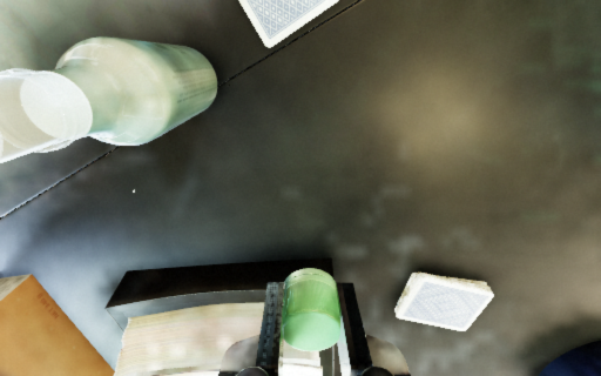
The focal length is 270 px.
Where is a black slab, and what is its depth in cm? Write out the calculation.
Pixel: (250, 279)
Edge pixels: (105, 305), (331, 258)
Span in pixels = sqrt((331 - 105)^2 + (305 - 258)^2) = 231 px
True span ≈ 21.9 cm
Depth = focal length * true span / span in pixels = 270 * 21.9 / 231 = 25.6 cm
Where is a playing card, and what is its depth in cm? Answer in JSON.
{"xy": [440, 299], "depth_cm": 29.8}
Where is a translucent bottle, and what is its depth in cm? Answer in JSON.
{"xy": [120, 100], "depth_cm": 10.7}
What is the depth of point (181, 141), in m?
0.23
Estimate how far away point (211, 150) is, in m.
0.24
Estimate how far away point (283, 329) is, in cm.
10.6
